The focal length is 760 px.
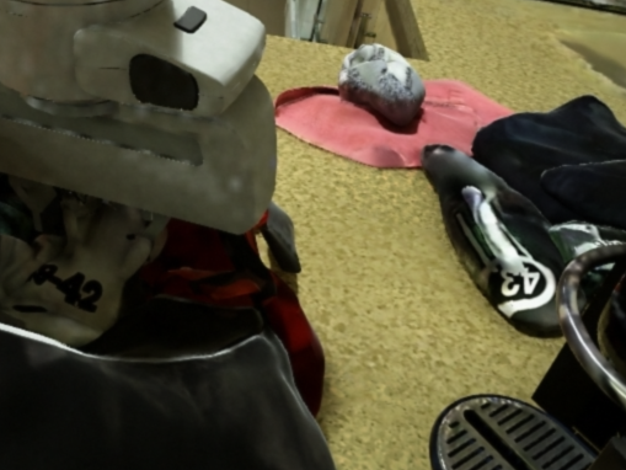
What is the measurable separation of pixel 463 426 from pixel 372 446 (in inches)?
2.78

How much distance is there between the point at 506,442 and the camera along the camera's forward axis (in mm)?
429

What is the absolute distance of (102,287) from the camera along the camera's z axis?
414 mm

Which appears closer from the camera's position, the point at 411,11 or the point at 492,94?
the point at 492,94

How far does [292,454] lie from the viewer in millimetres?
326

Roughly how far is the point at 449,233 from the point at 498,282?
0.234 ft

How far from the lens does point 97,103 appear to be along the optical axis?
1.141ft

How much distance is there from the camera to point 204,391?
0.316 meters

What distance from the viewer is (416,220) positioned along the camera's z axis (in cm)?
67.0

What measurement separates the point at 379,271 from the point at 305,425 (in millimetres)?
275

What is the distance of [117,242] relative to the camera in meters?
0.420

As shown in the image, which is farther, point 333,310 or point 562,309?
point 333,310

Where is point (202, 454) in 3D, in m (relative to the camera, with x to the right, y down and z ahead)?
(-0.043, 0.084, 0.294)

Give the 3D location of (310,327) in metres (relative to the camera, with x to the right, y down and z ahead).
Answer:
(-0.002, 0.053, 0.439)

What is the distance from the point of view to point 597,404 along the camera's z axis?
0.467 m

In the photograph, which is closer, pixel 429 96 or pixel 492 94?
pixel 429 96

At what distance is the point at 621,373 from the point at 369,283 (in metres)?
0.292
